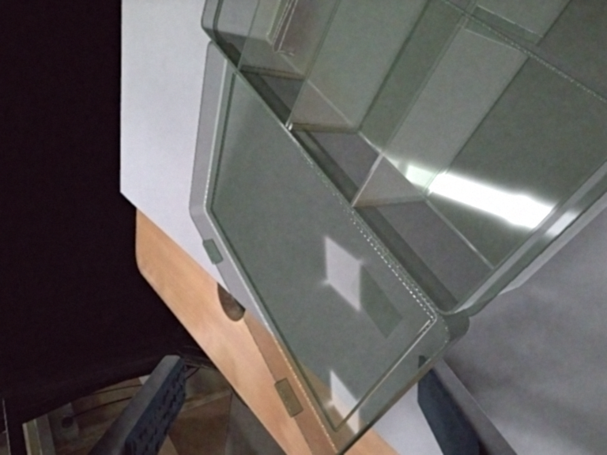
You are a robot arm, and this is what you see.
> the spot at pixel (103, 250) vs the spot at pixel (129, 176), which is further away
spot at pixel (103, 250)
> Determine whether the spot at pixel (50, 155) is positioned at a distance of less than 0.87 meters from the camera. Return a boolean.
False
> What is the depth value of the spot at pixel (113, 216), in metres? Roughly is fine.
1.34
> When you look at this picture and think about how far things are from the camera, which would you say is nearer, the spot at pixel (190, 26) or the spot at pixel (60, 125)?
spot at pixel (190, 26)
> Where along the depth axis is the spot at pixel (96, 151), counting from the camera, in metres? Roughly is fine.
1.21
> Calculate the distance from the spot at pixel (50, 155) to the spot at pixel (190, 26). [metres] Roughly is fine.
1.03
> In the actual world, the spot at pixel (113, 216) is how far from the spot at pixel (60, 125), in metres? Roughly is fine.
0.31
